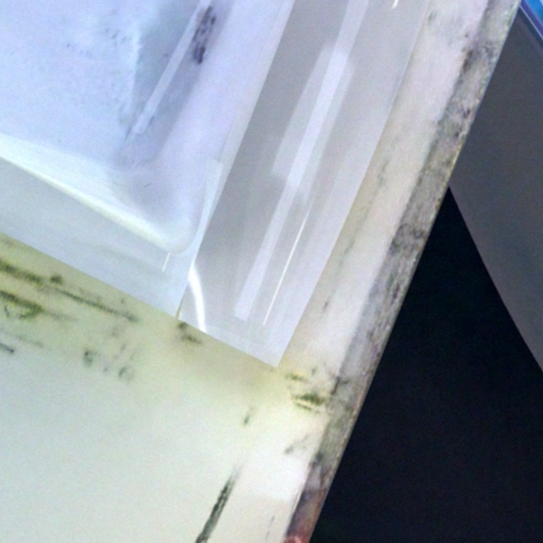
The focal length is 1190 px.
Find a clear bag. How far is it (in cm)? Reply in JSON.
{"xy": [340, 52], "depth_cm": 58.5}
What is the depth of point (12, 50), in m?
0.477
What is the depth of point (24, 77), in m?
0.472
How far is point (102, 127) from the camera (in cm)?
46.1
